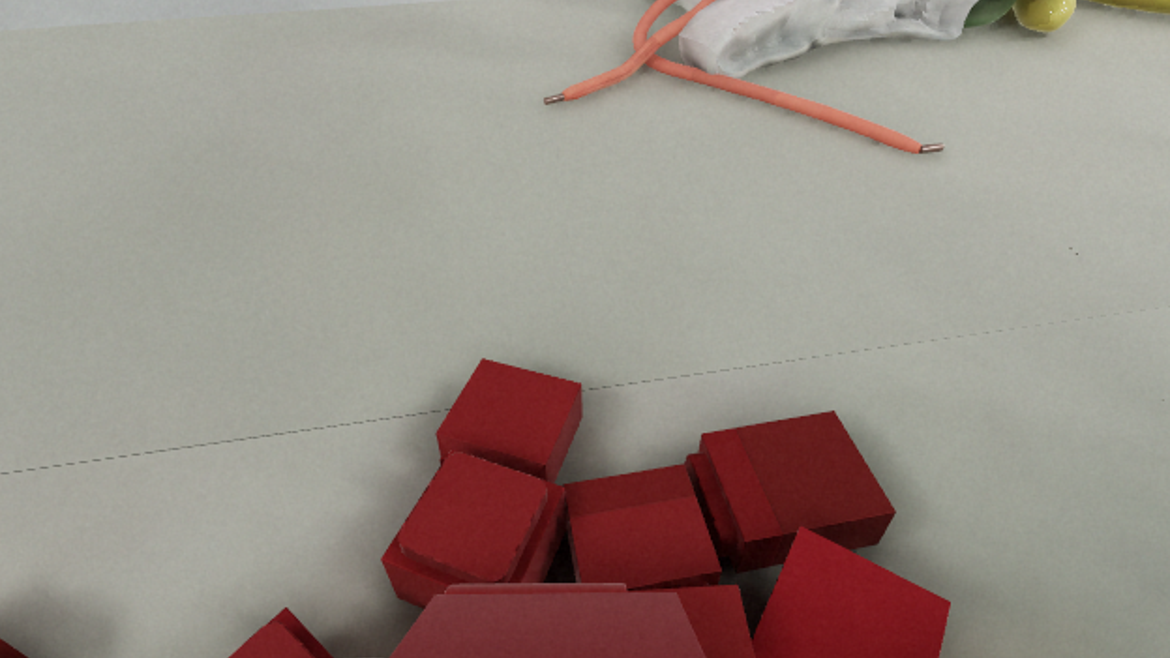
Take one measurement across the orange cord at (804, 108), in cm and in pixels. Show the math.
Real size ~ 16.7 cm
Edge pixels: (648, 58), (938, 151)
Apparent size = sqrt((938 - 648)**2 + (151 - 58)**2) = 305 px
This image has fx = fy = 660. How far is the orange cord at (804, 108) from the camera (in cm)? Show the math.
Depth = focal length * real size / apparent size = 660 * 16.7 / 305 = 36.1 cm
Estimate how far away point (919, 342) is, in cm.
22.4
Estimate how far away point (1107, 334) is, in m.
0.226
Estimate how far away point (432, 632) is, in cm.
7.3
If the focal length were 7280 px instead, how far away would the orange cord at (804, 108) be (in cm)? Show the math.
Depth = focal length * real size / apparent size = 7280 * 16.7 / 305 = 398.6 cm
